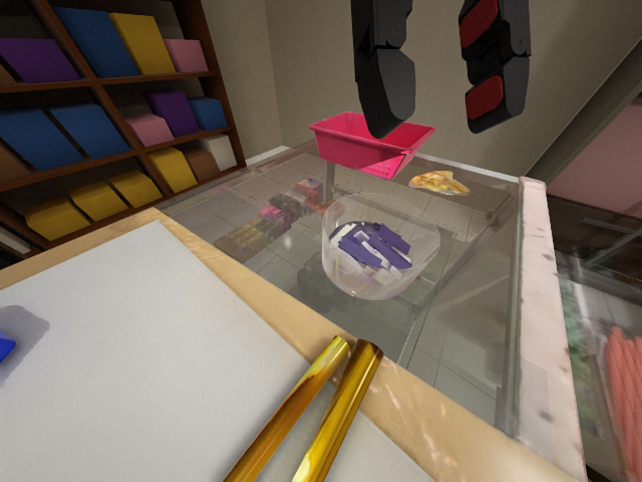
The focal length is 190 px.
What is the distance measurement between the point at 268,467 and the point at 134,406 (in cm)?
12.0

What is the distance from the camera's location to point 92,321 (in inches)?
7.81

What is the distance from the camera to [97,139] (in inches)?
51.34

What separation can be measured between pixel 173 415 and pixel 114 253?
240 millimetres

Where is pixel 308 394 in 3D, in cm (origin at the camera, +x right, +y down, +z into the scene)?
(-1.0, 12.1, 14.7)

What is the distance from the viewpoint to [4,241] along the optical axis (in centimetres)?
118.6

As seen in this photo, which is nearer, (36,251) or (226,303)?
(226,303)

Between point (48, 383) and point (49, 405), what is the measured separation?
2.1 centimetres

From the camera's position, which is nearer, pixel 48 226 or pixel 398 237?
pixel 398 237

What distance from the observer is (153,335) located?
0.190m

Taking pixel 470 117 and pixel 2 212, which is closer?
pixel 470 117

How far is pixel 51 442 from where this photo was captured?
13.8 centimetres

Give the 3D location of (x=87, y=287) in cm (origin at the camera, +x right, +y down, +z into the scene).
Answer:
(-28.3, 5.7, 22.6)

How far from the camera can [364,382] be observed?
0.149 metres

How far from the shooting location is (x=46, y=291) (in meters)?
0.221

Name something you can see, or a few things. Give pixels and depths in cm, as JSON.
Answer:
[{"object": "gold roll", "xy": [368, 360], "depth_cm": 15.8}, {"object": "purple strip", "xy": [390, 254], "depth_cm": 23.5}, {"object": "clear plastic tub", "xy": [412, 220], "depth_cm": 24.4}, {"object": "pink plastic basket", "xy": [353, 134], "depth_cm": 57.2}]

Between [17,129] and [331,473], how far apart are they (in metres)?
2.174

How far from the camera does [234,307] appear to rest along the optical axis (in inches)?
8.31
